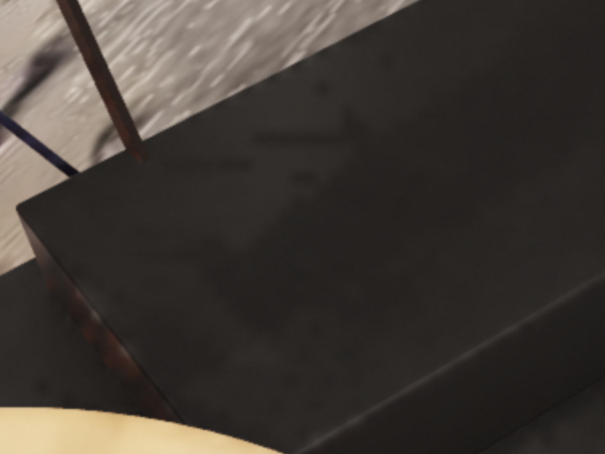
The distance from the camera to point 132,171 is 1216 millimeters.
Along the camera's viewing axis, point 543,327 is 1027 millimeters out.
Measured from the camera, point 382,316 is 1045 millimeters away.
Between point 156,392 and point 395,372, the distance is 154 millimeters.
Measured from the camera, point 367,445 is 997 millimeters away.
